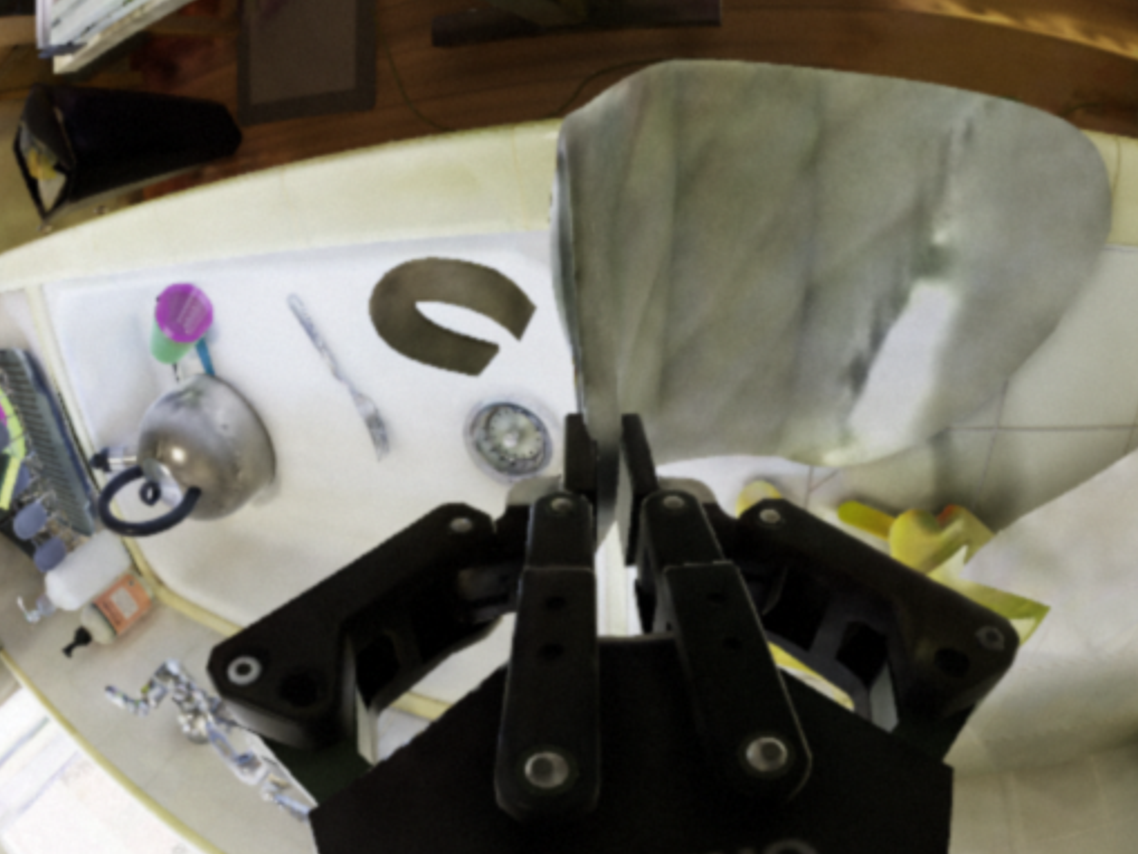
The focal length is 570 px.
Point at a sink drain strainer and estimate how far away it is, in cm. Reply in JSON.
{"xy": [504, 430], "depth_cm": 60.2}
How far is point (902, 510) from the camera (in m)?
0.287
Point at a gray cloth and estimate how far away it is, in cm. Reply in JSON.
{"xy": [759, 262], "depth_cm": 23.1}
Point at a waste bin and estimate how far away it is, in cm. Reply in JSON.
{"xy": [179, 133], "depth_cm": 116.7}
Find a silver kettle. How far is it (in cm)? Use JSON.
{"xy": [200, 412], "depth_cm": 61.0}
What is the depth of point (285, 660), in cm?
6.7
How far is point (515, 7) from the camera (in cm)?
79.7
